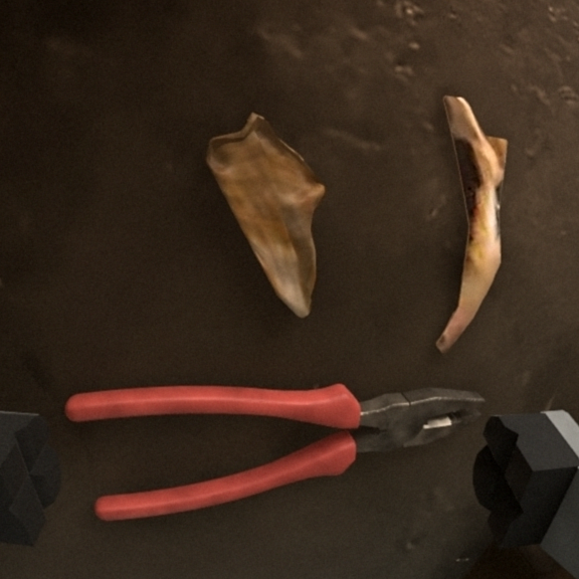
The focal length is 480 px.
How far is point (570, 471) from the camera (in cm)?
6.0
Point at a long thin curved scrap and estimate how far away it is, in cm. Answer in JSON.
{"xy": [481, 202], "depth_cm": 19.5}
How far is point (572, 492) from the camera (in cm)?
6.1
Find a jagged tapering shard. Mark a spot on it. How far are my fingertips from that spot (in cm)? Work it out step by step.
Where the fingertips would meet: pixel (265, 446), depth ≈ 8.1 cm
Jagged tapering shard: pixel (285, 185), depth ≈ 17.3 cm
Ahead = object depth − fingertip depth = 17.3 − 8.1 = 9.2 cm
Right of the fingertips ≈ 0.6 cm
Down from the fingertips ≈ -7.9 cm
Total distance = √(ahead² + right² + down²) = √(9.2² + 0.6² + (-7.9)²) = 12.1 cm
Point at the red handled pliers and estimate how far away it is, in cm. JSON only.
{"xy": [393, 418], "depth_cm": 23.2}
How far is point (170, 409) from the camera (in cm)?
20.0
